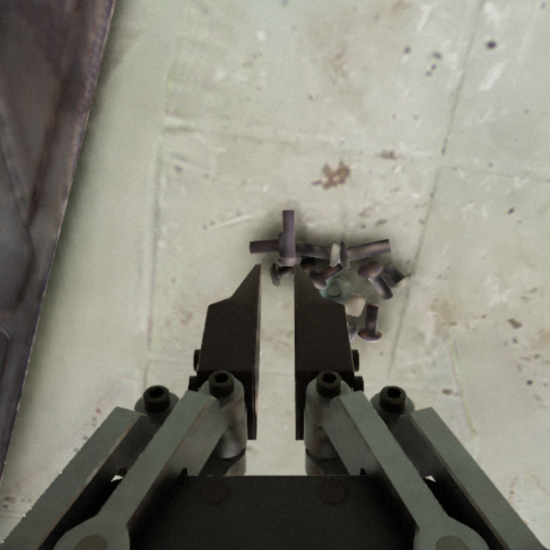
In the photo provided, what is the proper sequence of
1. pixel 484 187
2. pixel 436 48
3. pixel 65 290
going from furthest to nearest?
pixel 65 290, pixel 484 187, pixel 436 48

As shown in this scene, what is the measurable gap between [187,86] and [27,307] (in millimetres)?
100

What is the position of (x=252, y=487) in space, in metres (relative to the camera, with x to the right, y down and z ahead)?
(-0.004, 0.036, 0.117)

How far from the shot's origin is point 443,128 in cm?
21.5

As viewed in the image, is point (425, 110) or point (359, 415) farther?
point (425, 110)

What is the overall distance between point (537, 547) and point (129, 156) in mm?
170

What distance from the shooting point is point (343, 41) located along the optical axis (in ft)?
0.660

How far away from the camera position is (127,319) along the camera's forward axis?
0.256m

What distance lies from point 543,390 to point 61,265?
19.5 cm

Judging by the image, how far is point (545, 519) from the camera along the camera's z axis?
0.306 meters

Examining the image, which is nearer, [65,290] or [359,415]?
[359,415]

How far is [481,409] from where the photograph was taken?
27.5 centimetres

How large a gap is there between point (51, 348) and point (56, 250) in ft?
0.145

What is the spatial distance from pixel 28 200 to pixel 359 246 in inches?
4.55

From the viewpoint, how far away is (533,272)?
241 mm

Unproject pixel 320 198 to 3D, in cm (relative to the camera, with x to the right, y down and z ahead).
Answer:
(1.6, -2.7, 22.9)

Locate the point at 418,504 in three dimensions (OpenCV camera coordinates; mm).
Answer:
(22, 35, 105)

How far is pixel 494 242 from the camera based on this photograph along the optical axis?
236 mm

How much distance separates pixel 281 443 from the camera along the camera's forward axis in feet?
0.939

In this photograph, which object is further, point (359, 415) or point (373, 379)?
point (373, 379)

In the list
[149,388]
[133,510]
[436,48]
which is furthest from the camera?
[436,48]

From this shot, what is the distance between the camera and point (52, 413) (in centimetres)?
27.9

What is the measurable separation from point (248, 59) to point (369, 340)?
0.111 m
